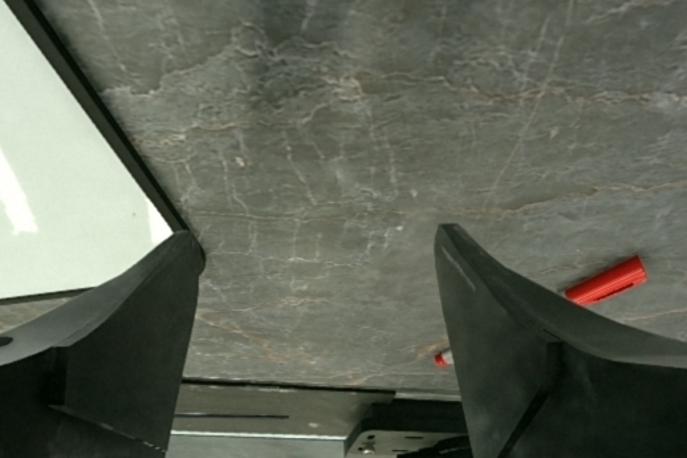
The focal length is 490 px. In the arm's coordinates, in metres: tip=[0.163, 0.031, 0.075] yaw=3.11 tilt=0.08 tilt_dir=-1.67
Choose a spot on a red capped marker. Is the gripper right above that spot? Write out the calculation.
Red capped marker: pixel (604, 290)
Where the gripper would land: (316, 115)
Error right in the image: about 0.146 m
Error up in the image: about -0.107 m
Image right, in the arm's axes = (cos(yaw), sin(yaw)) = (cos(3.11), sin(3.11)) = (-1.000, 0.032)
Image up, in the arm's axes = (-sin(yaw), cos(yaw)) = (-0.032, -1.000)
Move = error right * image right + error up * image up = 0.146 * (-1.000, 0.032) + (-0.107) * (-0.032, -1.000) = (-0.143, 0.112) m
Goal = tip + move = (0.163, 0.031) + (-0.143, 0.112) = (0.020, 0.143) m
Length of the move = sqrt((-0.143)^2 + 0.112^2) = 0.182 m
Lined up (within 0.02 m)? 0.182 >= 0.02, so no
